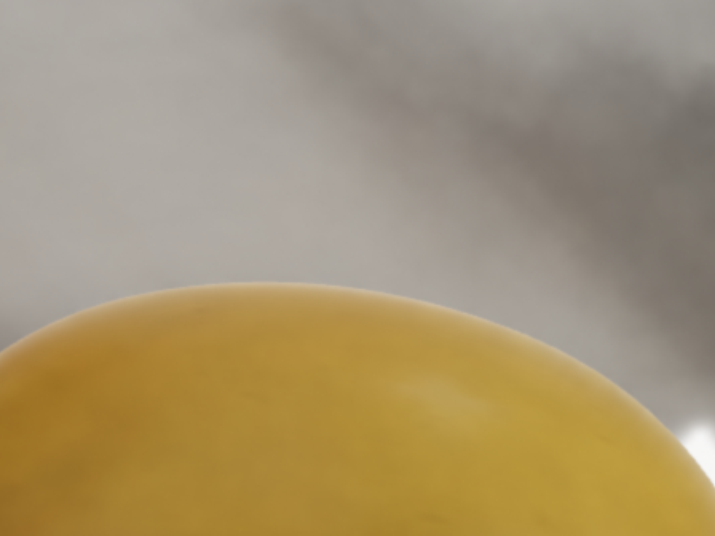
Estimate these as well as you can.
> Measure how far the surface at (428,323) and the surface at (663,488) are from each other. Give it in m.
0.02 m
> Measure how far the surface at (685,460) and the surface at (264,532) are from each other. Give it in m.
0.03 m
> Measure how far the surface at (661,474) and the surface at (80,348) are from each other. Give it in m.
0.04 m
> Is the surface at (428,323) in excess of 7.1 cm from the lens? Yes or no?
Yes
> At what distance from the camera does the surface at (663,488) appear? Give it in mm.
98 mm
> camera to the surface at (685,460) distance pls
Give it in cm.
11 cm
